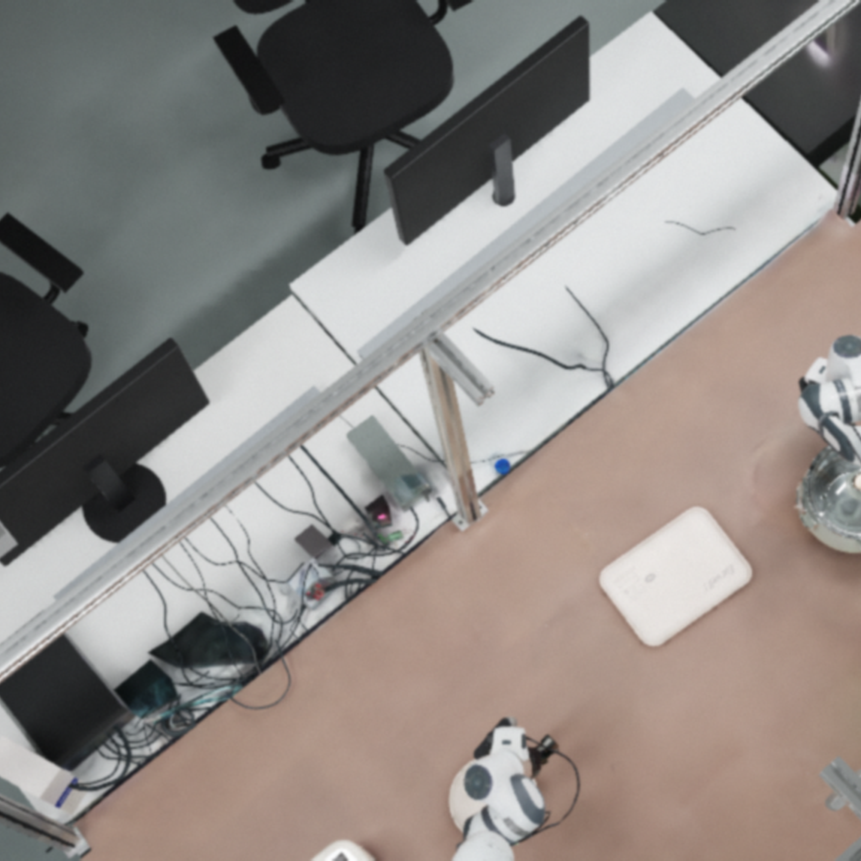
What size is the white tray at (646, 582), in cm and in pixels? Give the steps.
Physical span ~ 30.6 cm
Edges: (622, 614), (728, 538)
Span in the image = sqrt((728 - 622)**2 + (614 - 538)**2) = 130 px
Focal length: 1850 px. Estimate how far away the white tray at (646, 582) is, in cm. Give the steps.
Distance from the camera = focal length * physical span / span in the image = 1850 * 30.6 / 130 = 435.5 cm
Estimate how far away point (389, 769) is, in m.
4.160
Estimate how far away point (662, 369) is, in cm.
446.7
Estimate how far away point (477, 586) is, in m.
4.298
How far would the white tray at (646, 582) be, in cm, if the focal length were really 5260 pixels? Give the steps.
Distance from the camera = focal length * physical span / span in the image = 5260 * 30.6 / 130 = 1238.1 cm
